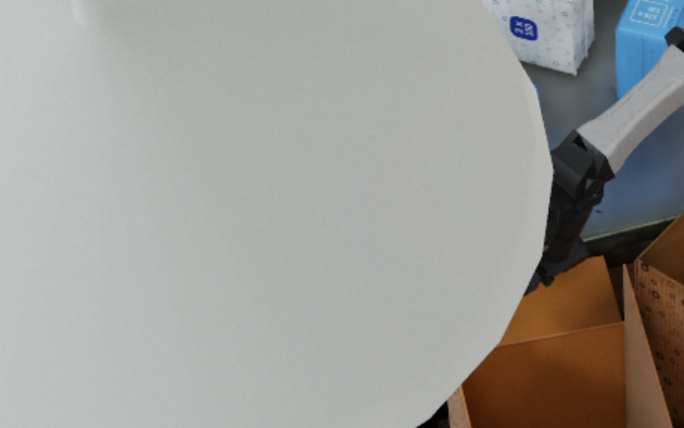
- what depth is the surface at (596, 60) at
Round it.
- approx. 4.7 m
- What is the direct line distance between the surface at (596, 60) and the surface at (540, 354)? Round it.
- approx. 0.5 m
- Give me the range from the camera to the surface at (540, 354). Round it.
- approx. 4.4 m
- What's the depth to the surface at (601, 288)? Round it.
- approx. 4.4 m
- Less than 2 m between the lens and the surface at (635, 88)?
- no
- From this vantage point, how far off is the surface at (646, 324)? Round it.
- approx. 4.4 m
